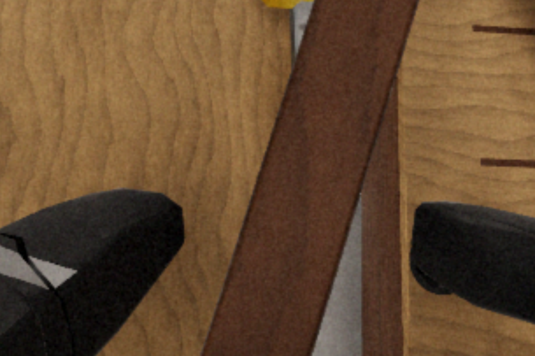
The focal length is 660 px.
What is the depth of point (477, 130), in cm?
13.7
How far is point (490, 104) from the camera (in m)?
0.139
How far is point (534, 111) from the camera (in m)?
0.140
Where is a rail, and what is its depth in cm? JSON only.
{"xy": [263, 288], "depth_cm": 7.3}
